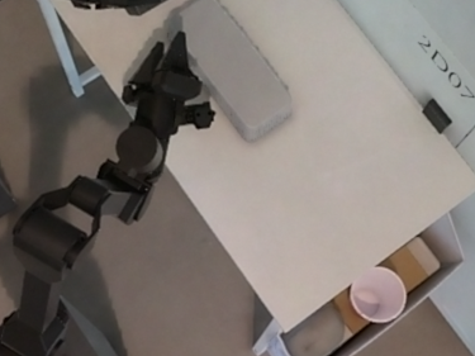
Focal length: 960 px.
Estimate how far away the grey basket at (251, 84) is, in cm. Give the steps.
Physical size ≈ 24.4 cm
Edges: (185, 8), (275, 129)
Apparent size = √((275 - 185)² + (129 - 8)²) = 151 px
Depth = focal length × physical size / apparent size = 960 × 24.4 / 151 = 155.1 cm
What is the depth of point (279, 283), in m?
1.481
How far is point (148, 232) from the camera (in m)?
2.249
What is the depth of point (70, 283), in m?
2.196
